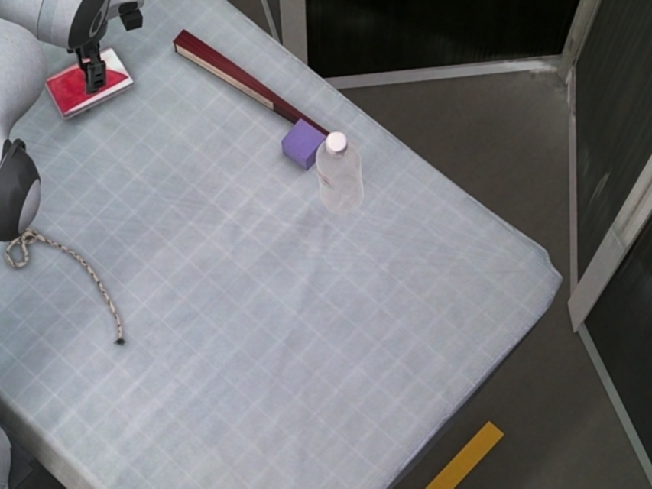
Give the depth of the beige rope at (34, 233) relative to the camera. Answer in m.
2.13 m or so.
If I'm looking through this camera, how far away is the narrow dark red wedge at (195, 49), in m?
Looks like 2.20 m.
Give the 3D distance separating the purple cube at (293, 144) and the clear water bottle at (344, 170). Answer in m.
Roughly 0.18 m.
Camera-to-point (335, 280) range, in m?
I'd estimate 2.12 m.
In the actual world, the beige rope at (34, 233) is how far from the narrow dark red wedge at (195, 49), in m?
That's roughly 0.39 m.
